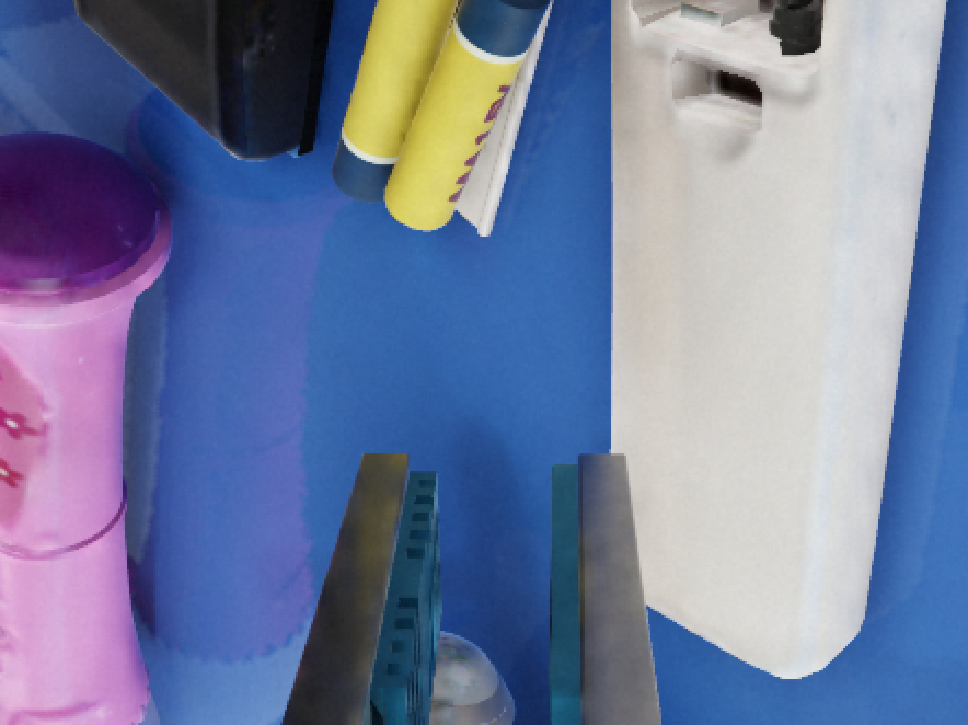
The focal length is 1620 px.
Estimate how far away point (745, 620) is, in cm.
21.2
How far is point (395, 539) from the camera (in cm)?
17.8
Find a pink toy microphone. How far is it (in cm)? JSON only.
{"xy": [51, 524], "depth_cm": 32.2}
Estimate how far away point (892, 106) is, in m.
0.168
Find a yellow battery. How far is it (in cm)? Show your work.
Location: (430, 156)
Opposite edges: (431, 75), (501, 107)
Apparent span = √((501 - 431)² + (107 - 75)²) = 77 px
Real span ≈ 1.0 cm
Distance = focal length · real span / apparent span = 1620 · 1.0 / 77 = 21.0 cm
